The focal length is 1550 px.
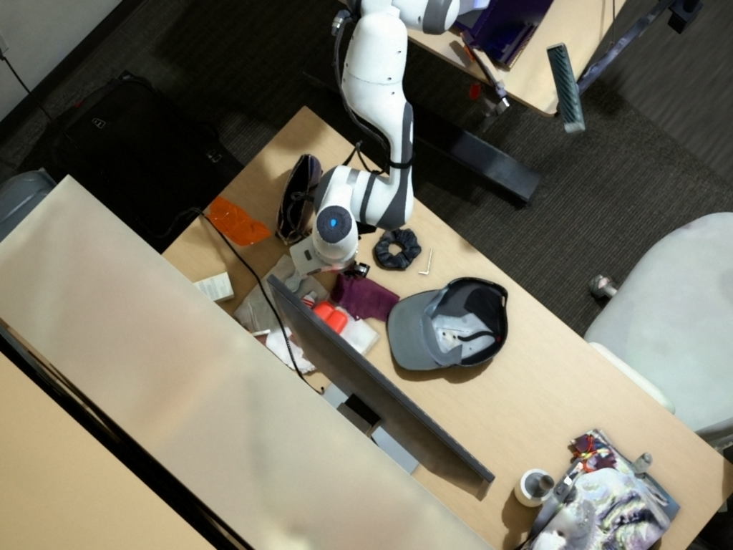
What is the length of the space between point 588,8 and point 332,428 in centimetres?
141.4

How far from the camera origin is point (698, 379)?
3521mm

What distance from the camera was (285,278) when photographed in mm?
3279

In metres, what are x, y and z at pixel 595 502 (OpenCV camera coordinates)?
(0.459, 0.456, 3.106)

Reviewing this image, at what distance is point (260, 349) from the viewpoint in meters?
2.465

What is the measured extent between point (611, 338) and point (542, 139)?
81.8cm

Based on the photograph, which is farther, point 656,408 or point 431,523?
point 656,408

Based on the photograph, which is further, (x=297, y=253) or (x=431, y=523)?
(x=297, y=253)

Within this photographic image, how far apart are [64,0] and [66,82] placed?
0.367 meters

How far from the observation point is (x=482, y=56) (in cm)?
333.4

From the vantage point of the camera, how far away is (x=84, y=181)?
389.6cm

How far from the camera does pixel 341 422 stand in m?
2.435

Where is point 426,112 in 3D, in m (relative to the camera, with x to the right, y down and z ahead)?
(0.158, -0.431, 4.099)

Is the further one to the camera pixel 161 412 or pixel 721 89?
pixel 721 89

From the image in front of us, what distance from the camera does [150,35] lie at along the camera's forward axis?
4.247 metres

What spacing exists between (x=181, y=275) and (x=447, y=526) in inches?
23.00

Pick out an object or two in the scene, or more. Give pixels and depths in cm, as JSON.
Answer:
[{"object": "black computer monitor", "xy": [409, 433], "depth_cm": 274.7}, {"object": "white cylinder", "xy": [535, 480], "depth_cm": 305.8}, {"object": "grey cap", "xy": [469, 336], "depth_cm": 324.8}, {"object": "dark scrunchie", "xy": [414, 251], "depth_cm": 327.4}, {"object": "black cable", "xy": [195, 209], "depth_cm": 332.5}, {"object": "orange bag", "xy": [225, 224], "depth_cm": 324.2}]

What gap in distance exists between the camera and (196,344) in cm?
246.6
